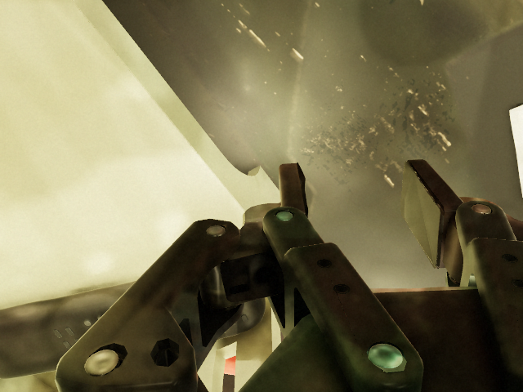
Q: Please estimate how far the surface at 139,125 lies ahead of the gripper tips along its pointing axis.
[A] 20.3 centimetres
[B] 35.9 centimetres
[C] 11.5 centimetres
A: [C] 11.5 centimetres
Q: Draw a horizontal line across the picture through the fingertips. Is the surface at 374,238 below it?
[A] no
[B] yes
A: [B] yes
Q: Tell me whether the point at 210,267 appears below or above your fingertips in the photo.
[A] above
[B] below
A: [B] below
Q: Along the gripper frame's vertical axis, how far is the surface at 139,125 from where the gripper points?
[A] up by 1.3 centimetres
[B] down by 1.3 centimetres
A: [B] down by 1.3 centimetres
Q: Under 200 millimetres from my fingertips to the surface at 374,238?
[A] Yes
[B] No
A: [B] No
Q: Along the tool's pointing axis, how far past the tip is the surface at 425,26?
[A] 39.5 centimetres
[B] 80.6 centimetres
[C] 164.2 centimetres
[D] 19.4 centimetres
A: [D] 19.4 centimetres
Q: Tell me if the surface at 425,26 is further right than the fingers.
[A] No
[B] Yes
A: [B] Yes
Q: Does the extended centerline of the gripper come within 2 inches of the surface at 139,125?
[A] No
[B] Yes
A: [A] No
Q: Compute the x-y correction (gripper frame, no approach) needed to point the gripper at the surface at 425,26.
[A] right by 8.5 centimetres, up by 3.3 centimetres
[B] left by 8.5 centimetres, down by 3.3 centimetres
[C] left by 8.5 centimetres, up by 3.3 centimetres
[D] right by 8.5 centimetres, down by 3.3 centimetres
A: [A] right by 8.5 centimetres, up by 3.3 centimetres
